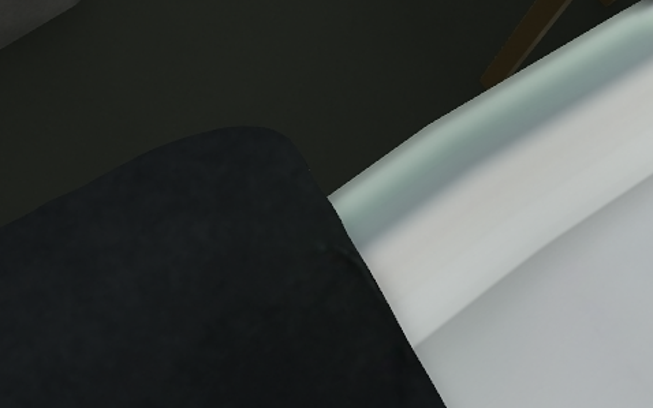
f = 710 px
what is distance of the spot at pixel (205, 339) to the camera
Reply in plain English.
The camera is 247mm from the spot at pixel (205, 339).
Tell me the distance between the camera and the spot at pixel (140, 336). Reply in plain English.
That's 245mm.
Estimate the camera's range to the spot at pixel (536, 15). Reply in plain English.
I'd estimate 917mm.
Give me the depth of the spot at pixel (359, 371). Reply in plain English.
About 255mm from the camera.
What distance separates the spot at pixel (94, 386) from the camera? Reply in plain English.
That's 239mm.
What is the depth value of the spot at pixel (23, 403)? Reply in plain English.
Depth: 235mm.
Estimate how far from the lens the spot at pixel (7, 399) is. Reply in plain English.
Looks like 235mm.
